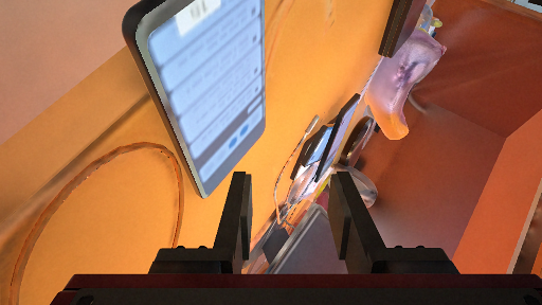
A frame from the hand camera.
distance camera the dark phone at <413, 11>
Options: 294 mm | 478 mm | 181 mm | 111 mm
478 mm
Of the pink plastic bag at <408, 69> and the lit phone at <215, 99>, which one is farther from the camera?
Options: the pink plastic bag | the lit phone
the pink plastic bag
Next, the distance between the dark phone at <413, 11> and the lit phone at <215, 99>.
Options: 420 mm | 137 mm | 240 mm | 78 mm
420 mm
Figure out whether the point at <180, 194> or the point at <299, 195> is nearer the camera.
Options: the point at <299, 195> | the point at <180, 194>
the point at <180, 194>
